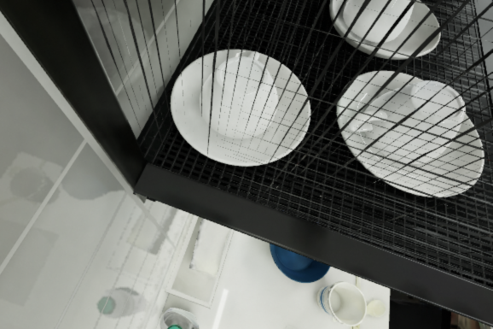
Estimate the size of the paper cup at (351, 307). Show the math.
Physical size: about 11.8 cm
Opposite edges: (331, 287), (363, 319)
Apparent size = sqrt((363 - 331)^2 + (319 - 287)^2) = 45 px
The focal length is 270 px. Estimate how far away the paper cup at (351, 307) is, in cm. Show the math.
Depth = focal length * physical size / apparent size = 270 * 11.8 / 45 = 70.8 cm
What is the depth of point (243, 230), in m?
0.20
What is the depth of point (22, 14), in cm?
7.8
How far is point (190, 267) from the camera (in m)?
0.67
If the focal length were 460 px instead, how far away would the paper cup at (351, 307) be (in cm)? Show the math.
Depth = focal length * physical size / apparent size = 460 * 11.8 / 45 = 120.6 cm
